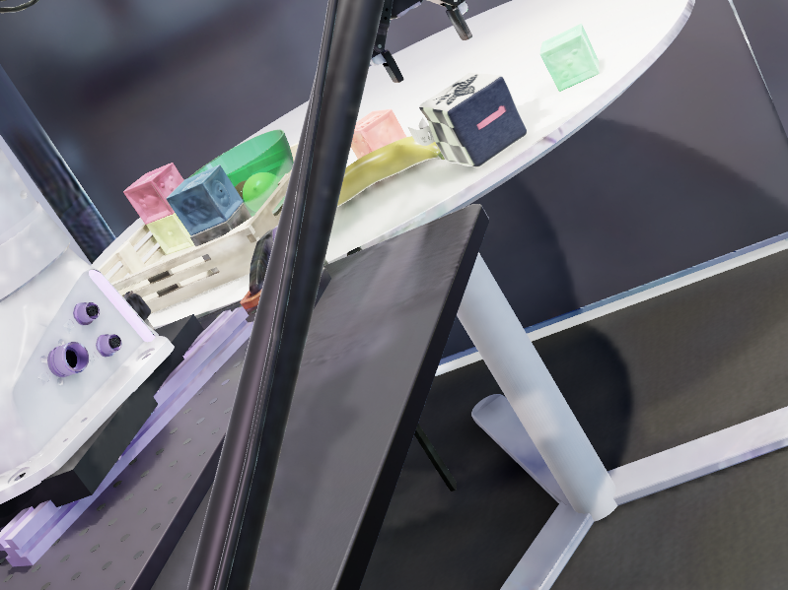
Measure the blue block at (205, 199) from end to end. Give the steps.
Physical span ~ 7.4 cm
Opposite edges: (178, 217), (231, 184)
Apparent span = sqrt((231 - 178)**2 + (217 - 184)**2) = 62 px
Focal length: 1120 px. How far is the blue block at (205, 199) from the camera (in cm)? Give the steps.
Depth = focal length * physical span / apparent span = 1120 * 7.4 / 62 = 133.7 cm
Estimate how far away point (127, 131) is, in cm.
245.5
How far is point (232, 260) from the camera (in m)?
1.278
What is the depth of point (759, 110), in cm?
224.5
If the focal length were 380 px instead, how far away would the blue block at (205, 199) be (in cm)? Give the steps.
Depth = focal length * physical span / apparent span = 380 * 7.4 / 62 = 45.4 cm
